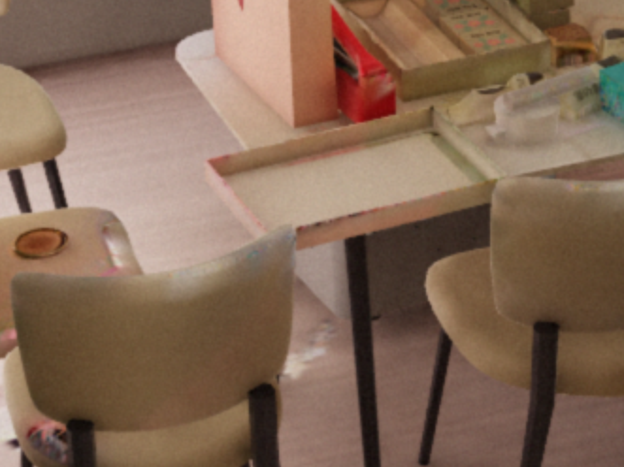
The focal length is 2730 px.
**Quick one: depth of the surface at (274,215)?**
4.36 meters

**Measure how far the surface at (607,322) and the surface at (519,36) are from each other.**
0.66 meters

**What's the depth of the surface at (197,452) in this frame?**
4.32 meters

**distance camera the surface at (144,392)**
4.19 meters

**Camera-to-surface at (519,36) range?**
4.84 meters

